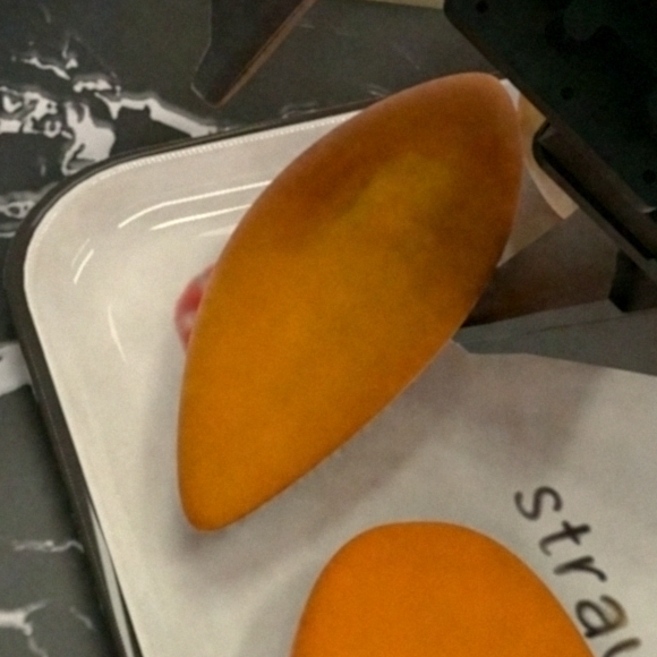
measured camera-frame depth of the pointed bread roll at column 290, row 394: 263mm
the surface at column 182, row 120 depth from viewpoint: 386mm
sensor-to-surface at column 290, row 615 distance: 287mm
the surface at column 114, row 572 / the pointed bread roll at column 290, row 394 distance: 55mm
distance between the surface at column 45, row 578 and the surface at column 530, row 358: 133mm
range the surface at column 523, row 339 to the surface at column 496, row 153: 50mm
